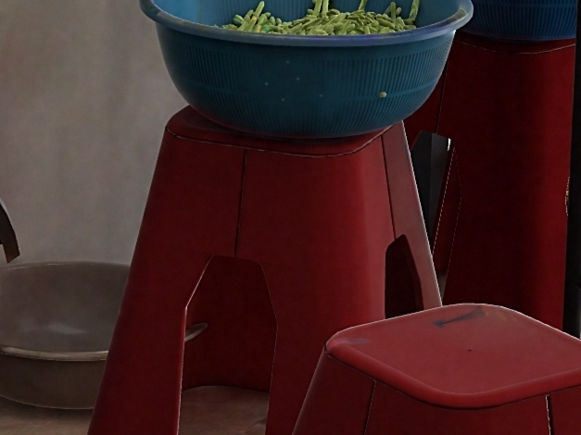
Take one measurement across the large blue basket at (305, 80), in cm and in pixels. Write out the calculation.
Physical size ≈ 36.4 cm
Edges: (160, 48), (450, 48)
Size in the image = 450 - 160 = 290 px
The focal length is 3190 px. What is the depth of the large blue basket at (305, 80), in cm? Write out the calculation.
Depth = focal length · physical size / size in the image = 3190 · 36.4 / 290 = 400.4 cm
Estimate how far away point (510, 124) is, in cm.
447.0
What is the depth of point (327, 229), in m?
3.965
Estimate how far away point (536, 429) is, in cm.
341.5
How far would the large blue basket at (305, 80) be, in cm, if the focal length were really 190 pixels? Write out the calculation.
Depth = focal length · physical size / size in the image = 190 · 36.4 / 290 = 23.8 cm
